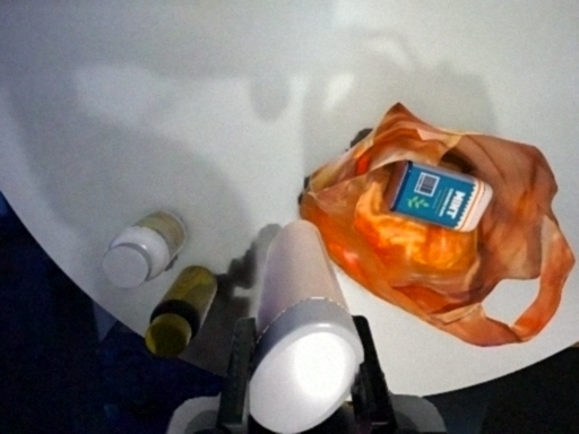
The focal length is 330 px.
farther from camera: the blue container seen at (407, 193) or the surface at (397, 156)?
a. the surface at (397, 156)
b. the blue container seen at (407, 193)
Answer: b.
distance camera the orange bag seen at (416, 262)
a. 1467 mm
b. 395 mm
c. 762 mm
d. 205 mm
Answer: b.
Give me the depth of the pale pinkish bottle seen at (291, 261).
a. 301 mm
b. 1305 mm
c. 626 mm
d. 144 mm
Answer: d.
